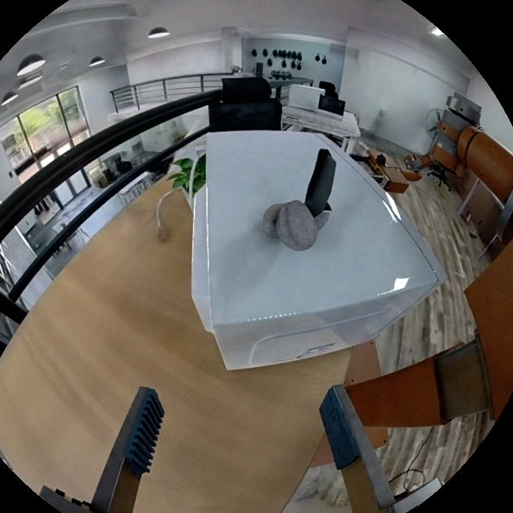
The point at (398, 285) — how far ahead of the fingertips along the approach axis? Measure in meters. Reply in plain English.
In the pointing direction, the distance still to close between the jaws and the point at (398, 285) is 0.097 m.
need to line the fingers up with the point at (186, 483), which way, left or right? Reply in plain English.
For alignment with the point at (186, 483), the direction of travel is left.
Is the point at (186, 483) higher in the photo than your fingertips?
No.
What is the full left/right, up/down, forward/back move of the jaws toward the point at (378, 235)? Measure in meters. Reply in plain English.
The TCP reaches the point at (378, 235) after a tool-frame translation of 0.176 m to the right, 0.059 m up and 0.159 m forward.
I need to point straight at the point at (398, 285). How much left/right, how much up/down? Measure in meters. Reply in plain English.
To point right at the point at (398, 285), I need to shift 0.170 m to the right and 0.018 m up.
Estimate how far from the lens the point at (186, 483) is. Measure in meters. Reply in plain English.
From where the picture was taken, the point at (186, 483) is about 0.221 m away.
